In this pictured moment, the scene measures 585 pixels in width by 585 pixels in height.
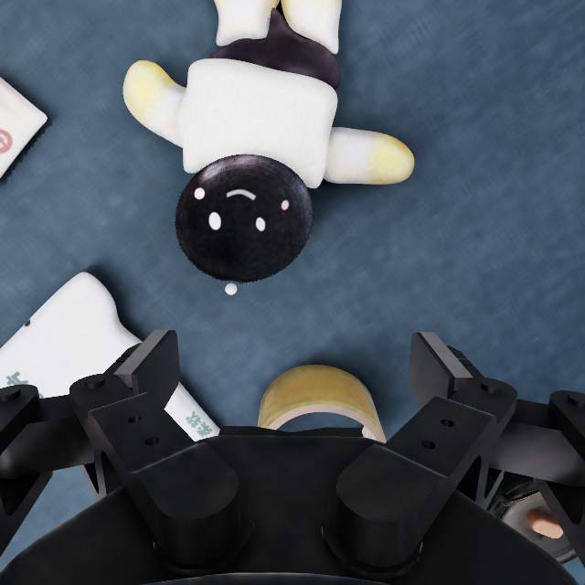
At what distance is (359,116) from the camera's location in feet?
0.866

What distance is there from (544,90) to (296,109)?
0.166 meters

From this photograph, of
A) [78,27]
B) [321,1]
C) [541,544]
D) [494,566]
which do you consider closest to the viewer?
[494,566]

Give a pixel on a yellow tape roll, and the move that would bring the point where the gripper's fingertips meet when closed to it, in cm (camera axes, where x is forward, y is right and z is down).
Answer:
(347,391), offset (12.6, 3.8, 4.7)

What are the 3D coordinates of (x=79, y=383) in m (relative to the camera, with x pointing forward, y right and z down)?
(0.104, -0.055, 0.023)

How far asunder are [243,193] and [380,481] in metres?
0.168

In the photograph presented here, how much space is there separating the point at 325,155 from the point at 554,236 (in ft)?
0.573

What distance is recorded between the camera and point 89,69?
25.9cm

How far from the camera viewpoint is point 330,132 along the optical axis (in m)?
0.242

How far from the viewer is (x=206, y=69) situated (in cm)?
21.8

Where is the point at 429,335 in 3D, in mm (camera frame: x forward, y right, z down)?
(139, 47, 15)

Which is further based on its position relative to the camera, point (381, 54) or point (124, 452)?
point (381, 54)

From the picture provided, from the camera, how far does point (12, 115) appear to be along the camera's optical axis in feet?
0.837

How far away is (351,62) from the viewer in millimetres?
256

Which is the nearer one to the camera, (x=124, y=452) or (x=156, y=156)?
(x=124, y=452)

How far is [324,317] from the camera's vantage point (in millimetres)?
303

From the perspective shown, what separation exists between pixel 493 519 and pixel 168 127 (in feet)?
0.790

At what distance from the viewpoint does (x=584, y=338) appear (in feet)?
0.997
